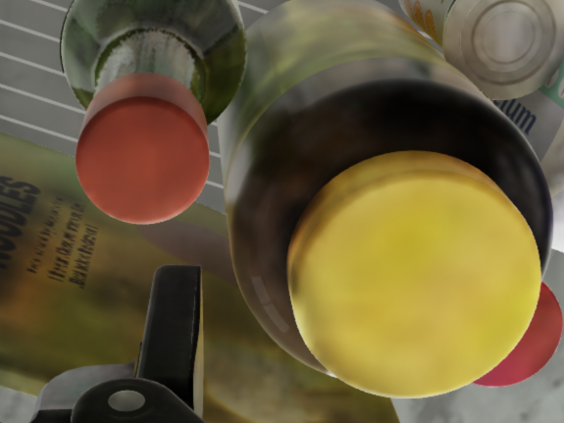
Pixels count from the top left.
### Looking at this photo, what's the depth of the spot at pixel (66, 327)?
258 mm

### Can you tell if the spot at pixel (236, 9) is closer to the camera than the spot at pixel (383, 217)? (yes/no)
no

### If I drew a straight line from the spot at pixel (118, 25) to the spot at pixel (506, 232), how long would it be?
102 mm

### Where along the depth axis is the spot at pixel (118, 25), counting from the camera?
246 mm

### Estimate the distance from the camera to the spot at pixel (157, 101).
187 mm

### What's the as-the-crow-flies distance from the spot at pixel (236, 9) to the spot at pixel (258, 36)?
60 mm

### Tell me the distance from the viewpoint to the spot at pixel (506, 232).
225 mm

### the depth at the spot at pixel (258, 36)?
336 mm

